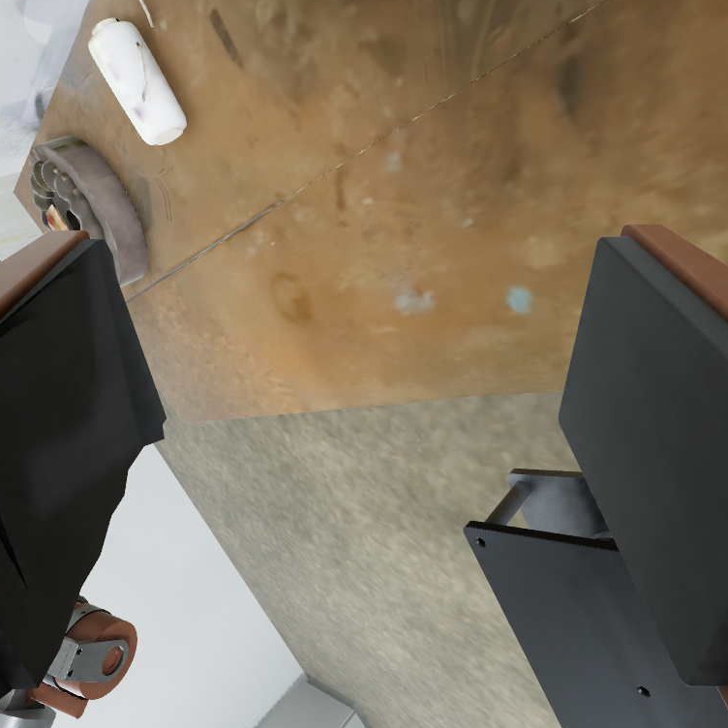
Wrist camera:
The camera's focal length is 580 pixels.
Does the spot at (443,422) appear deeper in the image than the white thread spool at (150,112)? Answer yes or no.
Yes
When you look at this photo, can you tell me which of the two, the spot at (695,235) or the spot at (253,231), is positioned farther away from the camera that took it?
spot at (253,231)
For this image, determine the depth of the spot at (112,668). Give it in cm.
50.5
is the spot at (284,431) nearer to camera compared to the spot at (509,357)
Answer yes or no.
No
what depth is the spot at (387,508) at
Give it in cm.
147.0
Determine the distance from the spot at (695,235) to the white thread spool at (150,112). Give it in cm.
32.5
